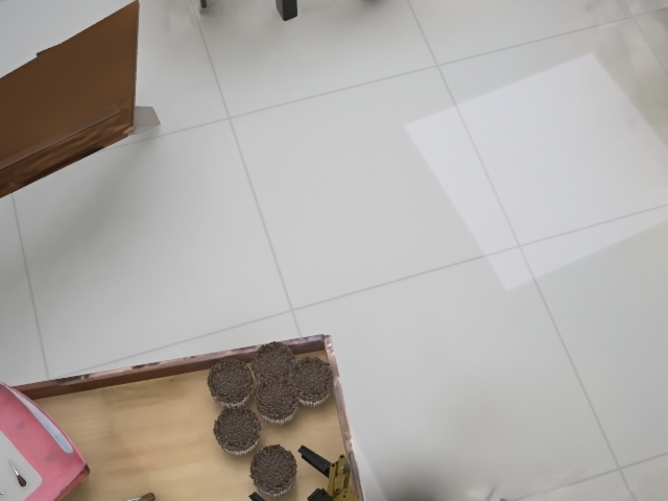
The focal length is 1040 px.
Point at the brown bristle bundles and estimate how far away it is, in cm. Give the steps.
Position in the image: (266, 363)
Edges: (251, 362), (296, 362)
Size in pixels = 296 - 251 = 45 px
Physical size ~ 7.2 cm
Distance = focal length * physical size / size in pixels = 1040 * 7.2 / 45 = 166.4 cm
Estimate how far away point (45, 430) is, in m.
1.613
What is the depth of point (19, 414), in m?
1.625
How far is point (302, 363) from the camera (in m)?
1.675
